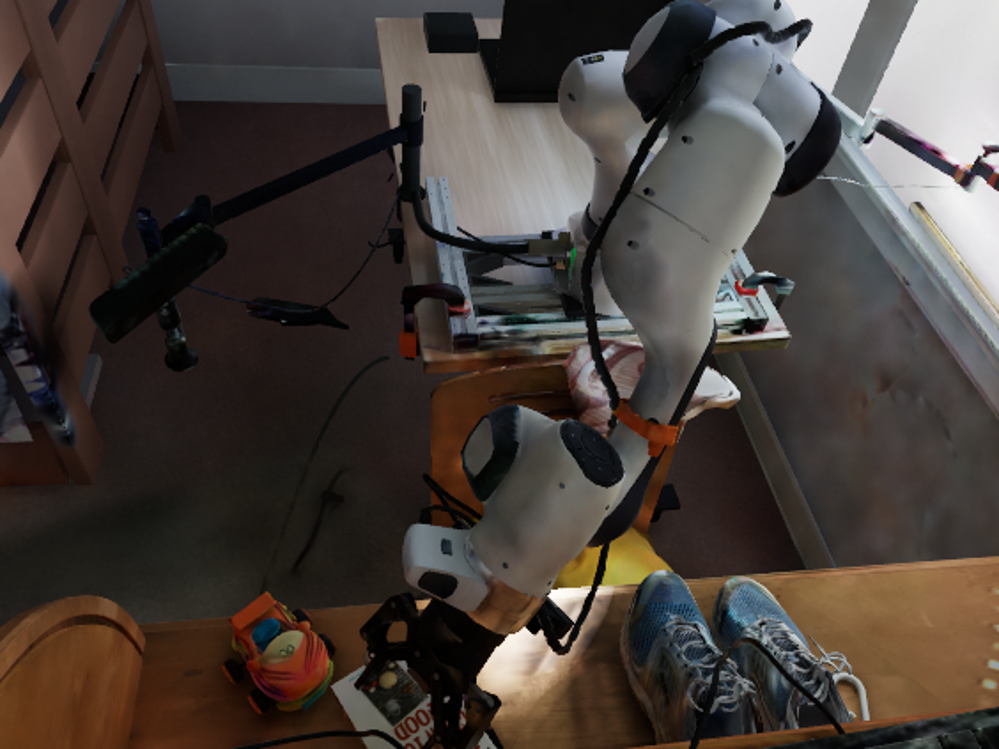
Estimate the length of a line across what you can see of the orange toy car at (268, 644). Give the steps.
Real size: about 12.5 cm
Opposite edges: (239, 611), (316, 700)
Size in the image = sqrt((316 - 239)^2 + (700 - 611)^2) = 118 px
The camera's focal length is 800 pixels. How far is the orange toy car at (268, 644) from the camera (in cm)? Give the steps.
Depth = focal length * real size / size in the image = 800 * 12.5 / 118 = 84.7 cm
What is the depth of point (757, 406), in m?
2.113
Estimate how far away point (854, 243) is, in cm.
167.1
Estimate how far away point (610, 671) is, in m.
0.919
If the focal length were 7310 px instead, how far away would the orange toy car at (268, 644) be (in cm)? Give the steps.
Depth = focal length * real size / size in the image = 7310 * 12.5 / 118 = 774.4 cm
